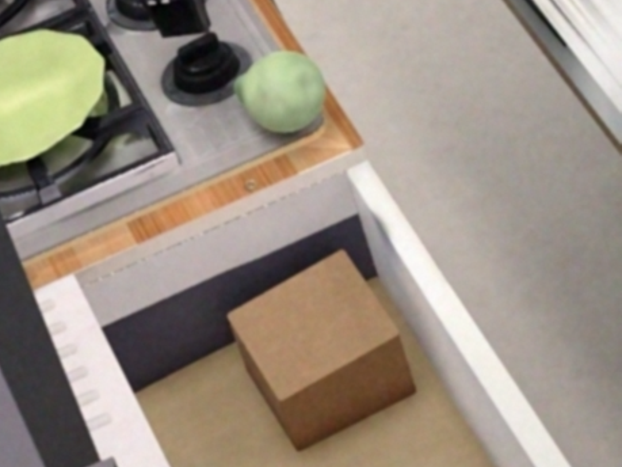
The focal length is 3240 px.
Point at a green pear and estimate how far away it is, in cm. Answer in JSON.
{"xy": [270, 84], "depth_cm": 160.5}
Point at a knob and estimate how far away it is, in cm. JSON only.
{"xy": [195, 65], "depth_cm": 166.8}
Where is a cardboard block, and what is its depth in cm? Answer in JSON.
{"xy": [336, 363], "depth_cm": 159.0}
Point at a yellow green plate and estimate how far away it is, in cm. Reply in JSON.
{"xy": [27, 90], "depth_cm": 167.7}
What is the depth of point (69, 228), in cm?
162.5
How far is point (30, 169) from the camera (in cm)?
163.3
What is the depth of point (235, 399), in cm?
164.7
